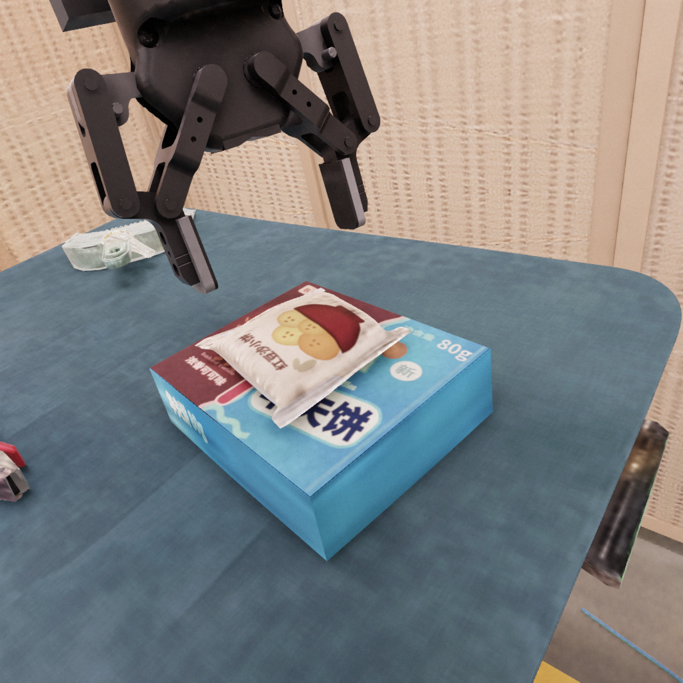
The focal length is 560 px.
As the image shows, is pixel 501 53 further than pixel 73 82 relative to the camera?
Yes

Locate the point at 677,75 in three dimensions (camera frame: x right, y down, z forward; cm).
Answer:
(40.0, -31.7, 66.1)

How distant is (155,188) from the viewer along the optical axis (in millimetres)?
263

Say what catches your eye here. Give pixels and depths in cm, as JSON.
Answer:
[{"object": "white packaged snack", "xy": [304, 355], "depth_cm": 30.1}, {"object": "light green dustpan", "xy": [135, 239], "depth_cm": 61.5}]

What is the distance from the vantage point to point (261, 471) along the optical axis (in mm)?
281

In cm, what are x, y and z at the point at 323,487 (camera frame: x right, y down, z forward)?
(-0.8, 6.6, 25.1)

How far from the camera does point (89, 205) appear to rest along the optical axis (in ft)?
3.738

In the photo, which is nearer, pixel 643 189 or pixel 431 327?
pixel 431 327

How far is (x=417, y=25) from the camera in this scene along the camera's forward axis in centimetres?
80.0

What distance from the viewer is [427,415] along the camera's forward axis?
0.958 ft

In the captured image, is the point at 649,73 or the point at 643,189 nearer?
the point at 649,73

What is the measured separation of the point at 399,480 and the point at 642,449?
0.540ft

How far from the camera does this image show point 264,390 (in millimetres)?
295

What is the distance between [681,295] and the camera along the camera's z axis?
787 mm

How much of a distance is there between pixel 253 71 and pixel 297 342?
0.449ft

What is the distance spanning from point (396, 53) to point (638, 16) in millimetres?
329

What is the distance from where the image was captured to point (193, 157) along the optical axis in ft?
0.807

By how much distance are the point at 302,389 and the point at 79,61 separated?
110.8 centimetres
